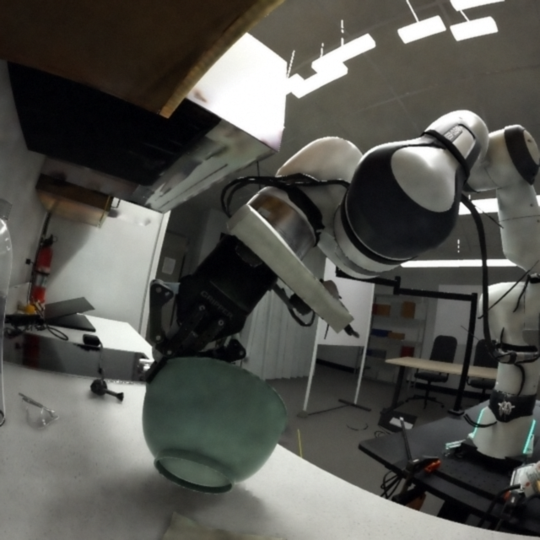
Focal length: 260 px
What is the true 3D distance from the fire extinguisher @ (43, 270) to the spot at pixel (170, 397)? A rough figure will do.
=> As the crow flies, the fire extinguisher @ (43, 270) to the spot at pixel (170, 397) is 119 centimeters.
In this picture, how far from the camera is the fire extinguisher @ (43, 270)? A rough figure will do.
=> From the viewpoint of this photo, the fire extinguisher @ (43, 270) is 90 centimeters away.
Along the viewing direction, how far away is the laptop @ (72, 321)? A rough figure will do.
=> The camera sees the laptop @ (72, 321) at a depth of 90 centimeters.
depth of the spot at pixel (170, 397)
A rough figure will do.
=> The spot at pixel (170, 397) sits 20 centimeters from the camera.
What's the depth of the spot at pixel (224, 21) in this frame? A rough figure will do.
=> In camera coordinates, the spot at pixel (224, 21) has a depth of 17 centimeters.
